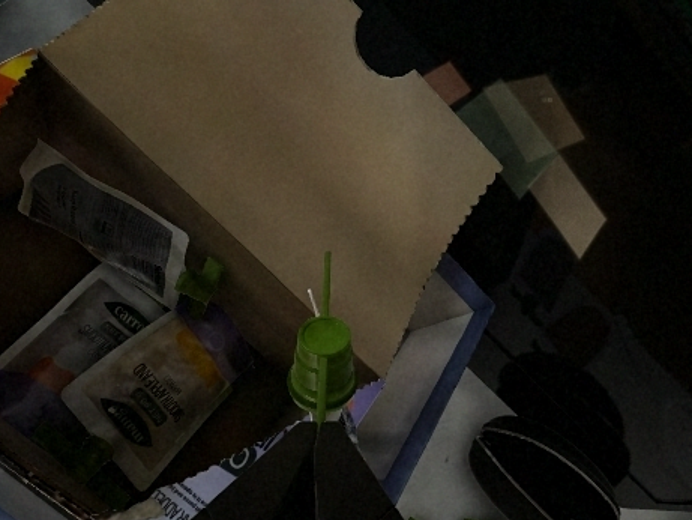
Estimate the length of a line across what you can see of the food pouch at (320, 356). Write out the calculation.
Actual size ≈ 1.4 cm
Endpoints: (294, 358), (352, 354)
Size in pixels = √((352 − 294)² + (358 − 354)²) = 58 px
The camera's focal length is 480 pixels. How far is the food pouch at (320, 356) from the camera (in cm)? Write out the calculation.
Depth = focal length × actual size ÷ size in pixels = 480 × 1.4 ÷ 58 = 11.6 cm
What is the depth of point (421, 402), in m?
0.34
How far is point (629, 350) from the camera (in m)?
0.35
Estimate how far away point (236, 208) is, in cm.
24.1
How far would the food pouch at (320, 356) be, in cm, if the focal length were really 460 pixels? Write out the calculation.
Depth = focal length × actual size ÷ size in pixels = 460 × 1.4 ÷ 58 = 11.1 cm
